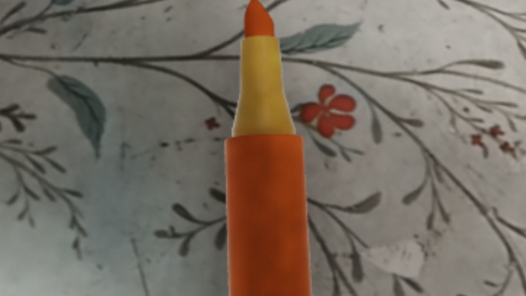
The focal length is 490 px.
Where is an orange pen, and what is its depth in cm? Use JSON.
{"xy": [276, 257], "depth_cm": 8.1}
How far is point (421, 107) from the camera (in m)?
0.14
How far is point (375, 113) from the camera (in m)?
0.14
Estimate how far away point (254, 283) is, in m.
0.08
